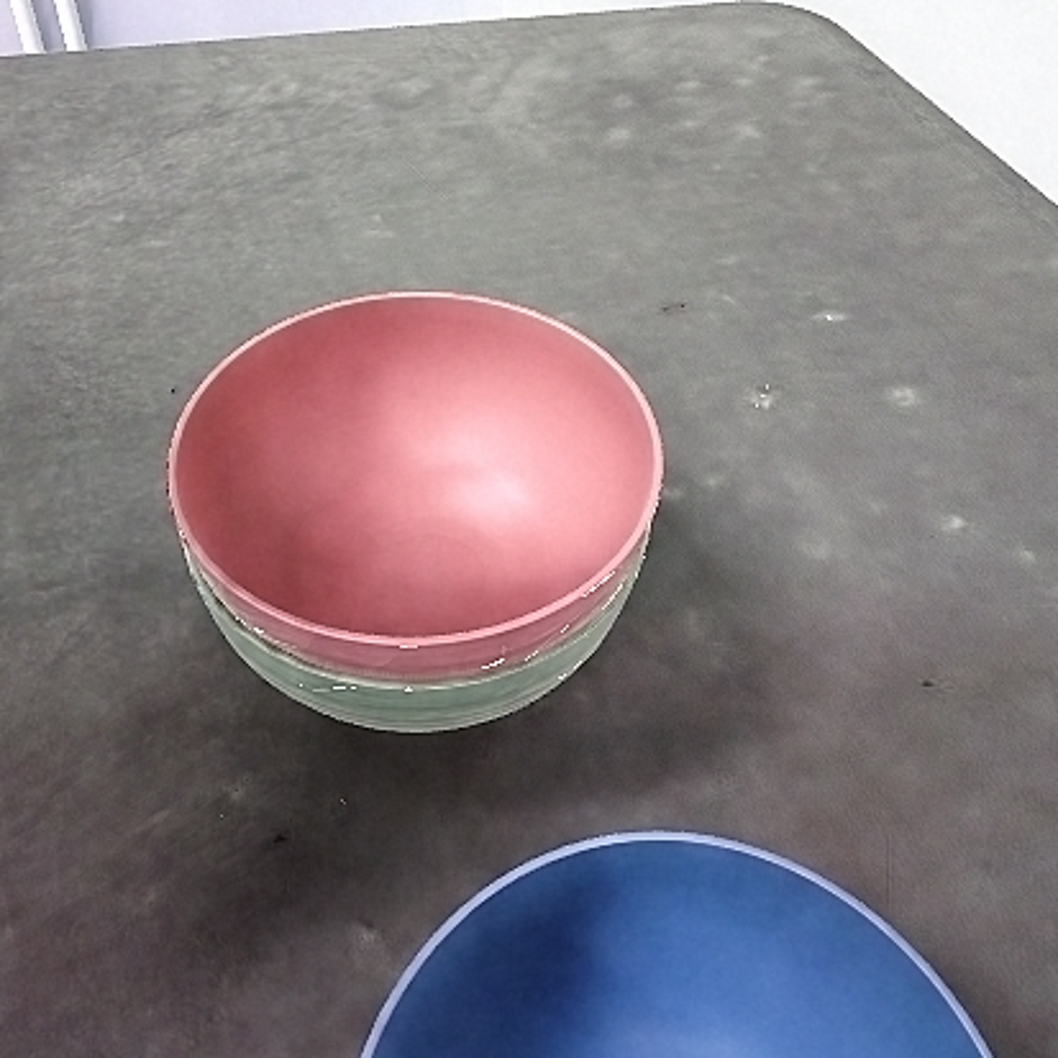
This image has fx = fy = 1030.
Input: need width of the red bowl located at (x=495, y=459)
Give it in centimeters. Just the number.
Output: 14.6
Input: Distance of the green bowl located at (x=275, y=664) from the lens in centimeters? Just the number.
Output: 28.7
